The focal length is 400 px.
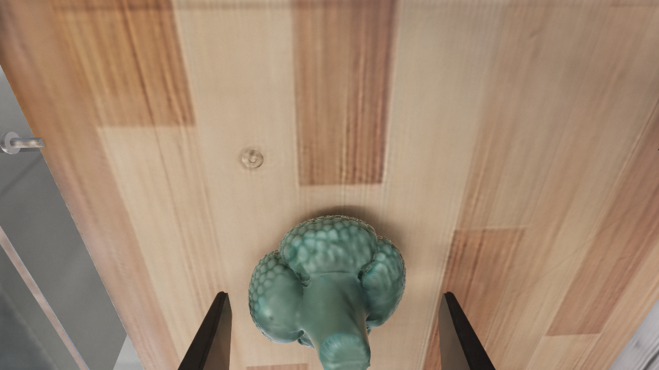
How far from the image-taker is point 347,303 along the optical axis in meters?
0.12

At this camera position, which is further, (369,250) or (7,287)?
(7,287)

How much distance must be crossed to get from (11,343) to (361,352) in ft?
1.70

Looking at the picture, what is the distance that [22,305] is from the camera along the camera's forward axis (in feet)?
1.40

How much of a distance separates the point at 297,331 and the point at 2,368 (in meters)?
0.54

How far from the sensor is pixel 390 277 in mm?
128

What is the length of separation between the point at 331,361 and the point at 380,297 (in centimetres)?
2.9

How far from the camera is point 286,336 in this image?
4.94 inches

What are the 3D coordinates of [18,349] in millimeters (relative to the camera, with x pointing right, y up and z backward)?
(-354, -188, -453)

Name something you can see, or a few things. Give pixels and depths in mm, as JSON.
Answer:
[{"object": "green toy broccoli", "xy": [336, 278], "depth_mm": 122}]

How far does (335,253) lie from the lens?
0.12m

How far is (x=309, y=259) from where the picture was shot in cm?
12.4

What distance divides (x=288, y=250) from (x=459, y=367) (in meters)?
0.06

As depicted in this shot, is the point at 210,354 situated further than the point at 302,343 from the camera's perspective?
No

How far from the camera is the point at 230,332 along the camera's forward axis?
0.13 m

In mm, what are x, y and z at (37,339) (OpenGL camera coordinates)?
(-330, -175, -449)

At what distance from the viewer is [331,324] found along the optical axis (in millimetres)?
109
